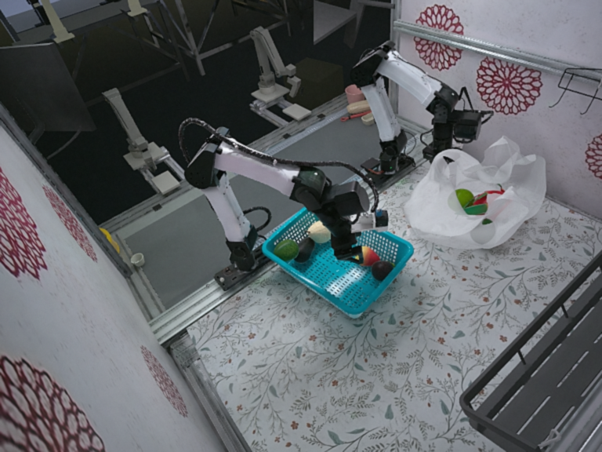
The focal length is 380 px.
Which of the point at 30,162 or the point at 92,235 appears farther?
the point at 92,235

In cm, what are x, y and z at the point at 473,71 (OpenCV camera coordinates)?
(56.4, -50.6, 123.3)

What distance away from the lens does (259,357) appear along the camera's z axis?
3.127 feet

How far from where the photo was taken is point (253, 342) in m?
0.98

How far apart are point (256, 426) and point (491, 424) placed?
0.56 meters

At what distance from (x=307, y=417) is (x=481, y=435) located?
0.36 metres

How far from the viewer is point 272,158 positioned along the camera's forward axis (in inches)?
31.87

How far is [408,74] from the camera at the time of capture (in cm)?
104.9

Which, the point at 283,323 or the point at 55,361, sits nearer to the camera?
the point at 55,361

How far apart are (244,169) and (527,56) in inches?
33.71

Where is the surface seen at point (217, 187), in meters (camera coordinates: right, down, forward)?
(-0.195, -0.091, 0.883)

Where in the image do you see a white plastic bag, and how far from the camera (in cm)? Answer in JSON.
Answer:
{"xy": [439, 219], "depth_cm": 98.6}

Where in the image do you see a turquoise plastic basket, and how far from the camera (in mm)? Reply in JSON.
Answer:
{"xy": [404, 249], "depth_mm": 1006}

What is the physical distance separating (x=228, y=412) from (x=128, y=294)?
0.45m

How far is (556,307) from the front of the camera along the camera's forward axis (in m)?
0.56

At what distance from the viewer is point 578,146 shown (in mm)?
1100

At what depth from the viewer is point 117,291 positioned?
3.054 ft

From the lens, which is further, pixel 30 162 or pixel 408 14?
pixel 408 14

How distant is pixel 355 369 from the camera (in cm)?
89.7
